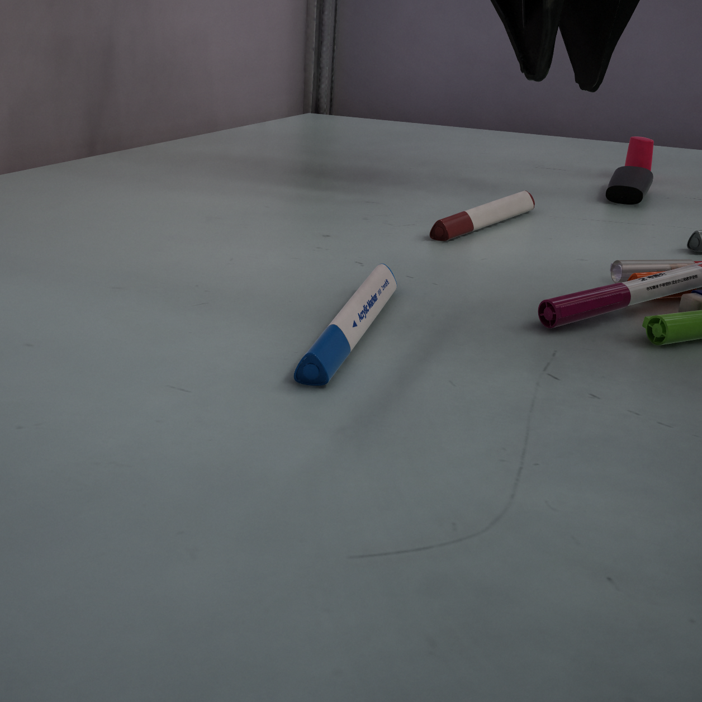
I'm trying to tell which is farther from the camera, the brown pen cap at pixel x=458, y=229 or the blue pen cap at pixel x=322, y=358. Format: JSON
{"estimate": "brown pen cap"}
The light green pen cap at pixel x=678, y=326 is how far from the camera (inches)? Format: JSON
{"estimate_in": 14.4}
Please determine how far apart the blue pen cap at pixel x=322, y=358 and the white pen at pixel x=380, y=290 are. (Unit: inches) Format: JSON
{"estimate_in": 3.5}
